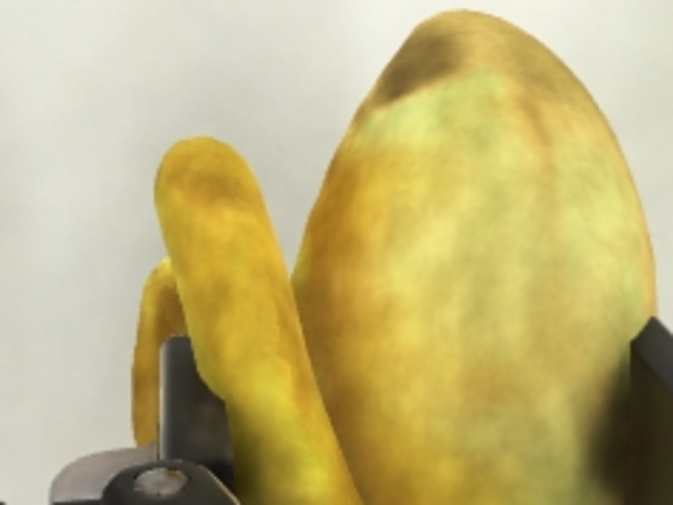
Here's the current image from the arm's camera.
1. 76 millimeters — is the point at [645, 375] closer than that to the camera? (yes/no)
no
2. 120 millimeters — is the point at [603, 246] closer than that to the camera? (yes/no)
no
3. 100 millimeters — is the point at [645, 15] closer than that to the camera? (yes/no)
no
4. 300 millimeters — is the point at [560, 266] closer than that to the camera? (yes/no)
yes
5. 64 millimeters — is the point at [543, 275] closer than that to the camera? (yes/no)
no
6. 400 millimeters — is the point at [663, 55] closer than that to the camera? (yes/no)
yes
